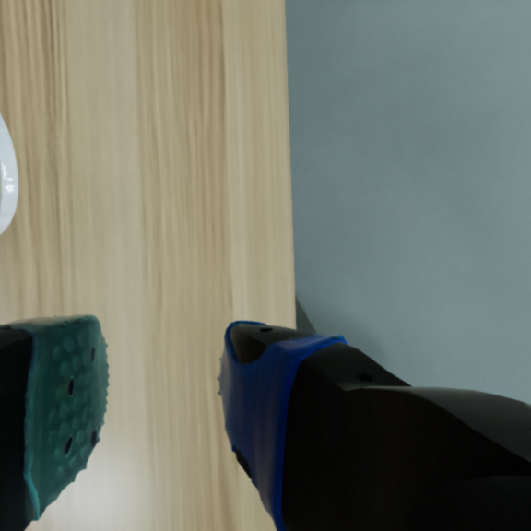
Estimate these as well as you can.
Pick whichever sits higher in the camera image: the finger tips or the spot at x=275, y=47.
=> The spot at x=275, y=47.
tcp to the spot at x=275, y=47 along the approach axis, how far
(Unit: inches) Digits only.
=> 13.9
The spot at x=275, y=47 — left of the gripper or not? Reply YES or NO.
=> NO.
